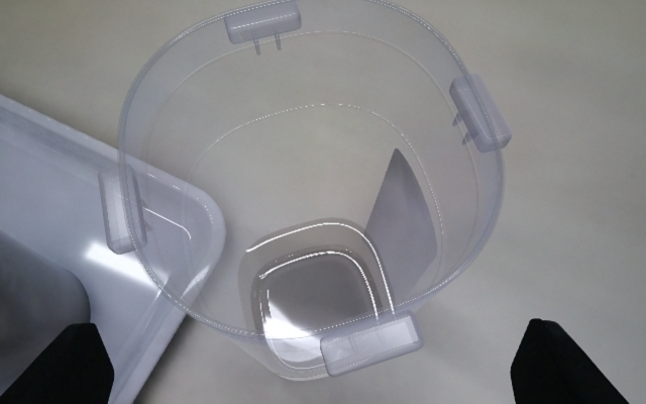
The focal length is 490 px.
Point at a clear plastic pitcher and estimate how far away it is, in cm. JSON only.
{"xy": [297, 162], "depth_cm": 18.1}
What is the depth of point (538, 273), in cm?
26.1
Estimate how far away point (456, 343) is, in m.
0.246
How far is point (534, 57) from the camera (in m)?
0.321
